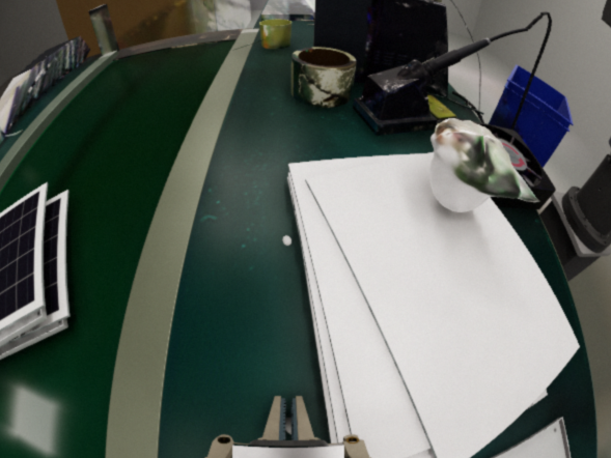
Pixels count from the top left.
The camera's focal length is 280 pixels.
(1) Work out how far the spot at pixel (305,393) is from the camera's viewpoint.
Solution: 173 millimetres
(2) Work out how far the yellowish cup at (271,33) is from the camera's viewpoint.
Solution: 483 millimetres
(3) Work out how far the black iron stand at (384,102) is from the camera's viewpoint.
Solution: 317 millimetres
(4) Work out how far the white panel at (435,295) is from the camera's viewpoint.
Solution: 188 millimetres
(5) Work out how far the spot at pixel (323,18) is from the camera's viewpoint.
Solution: 336 millimetres
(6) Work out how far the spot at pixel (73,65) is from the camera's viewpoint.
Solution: 545 millimetres
